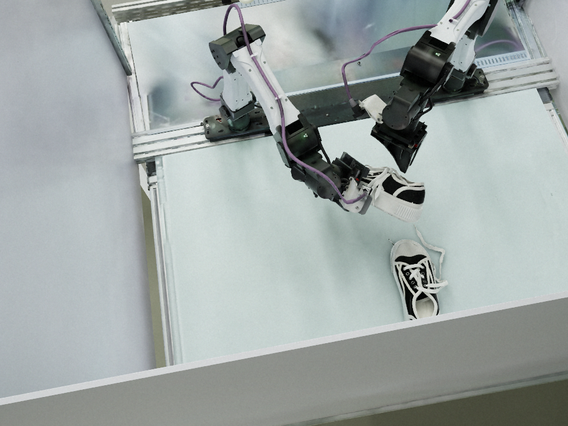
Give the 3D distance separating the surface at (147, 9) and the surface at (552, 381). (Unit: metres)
1.57 meters.
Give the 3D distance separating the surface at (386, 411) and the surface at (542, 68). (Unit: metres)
1.07 meters.
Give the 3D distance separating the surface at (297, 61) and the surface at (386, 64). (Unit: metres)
0.26 meters.
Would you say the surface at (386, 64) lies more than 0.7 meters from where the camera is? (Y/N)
Y.
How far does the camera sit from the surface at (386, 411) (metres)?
1.24 meters.
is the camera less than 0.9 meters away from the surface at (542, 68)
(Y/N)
N.
